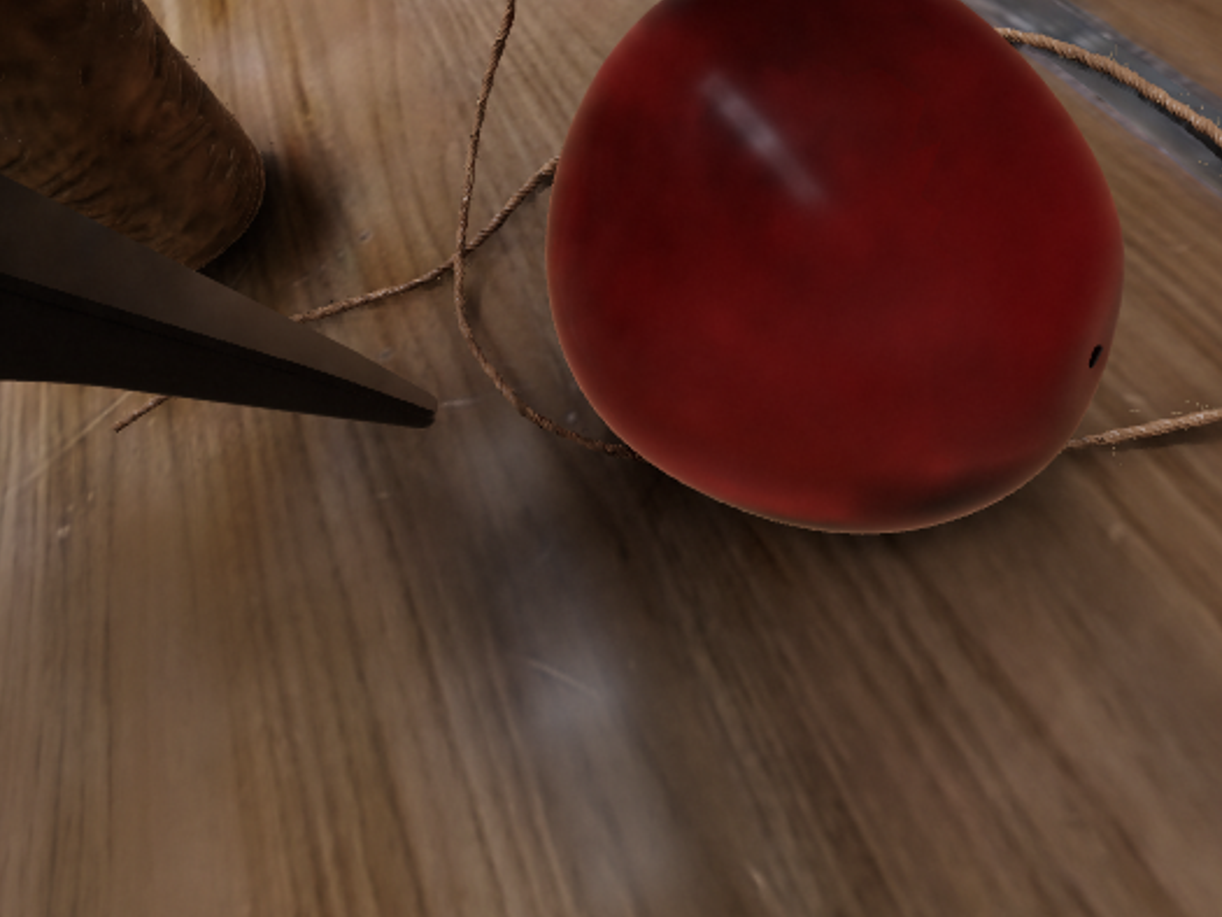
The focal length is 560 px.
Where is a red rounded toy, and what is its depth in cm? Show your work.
Pixel: (734, 287)
Edges: (574, 116), (1100, 379)
Size in pixels = sqrt((1100 - 574)**2 + (379 - 116)**2) = 588 px
Actual size ~ 7.3 cm
Distance from the camera = focal length * actual size / size in pixels = 560 * 7.3 / 588 = 7.0 cm
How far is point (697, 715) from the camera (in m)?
0.10
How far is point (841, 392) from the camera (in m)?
0.06
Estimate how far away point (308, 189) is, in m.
0.18
